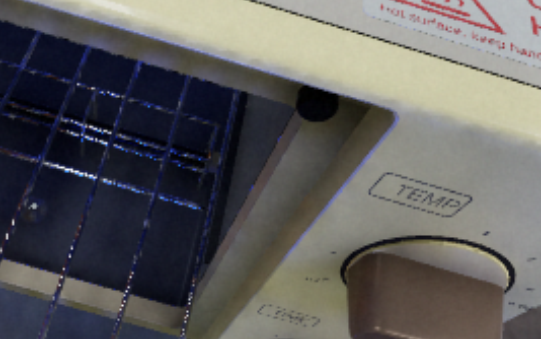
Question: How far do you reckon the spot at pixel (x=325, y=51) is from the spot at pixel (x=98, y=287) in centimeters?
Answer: About 16.6cm

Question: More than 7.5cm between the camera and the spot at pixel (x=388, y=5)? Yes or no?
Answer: Yes

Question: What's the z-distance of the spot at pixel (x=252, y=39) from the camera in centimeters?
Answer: About 9.1cm

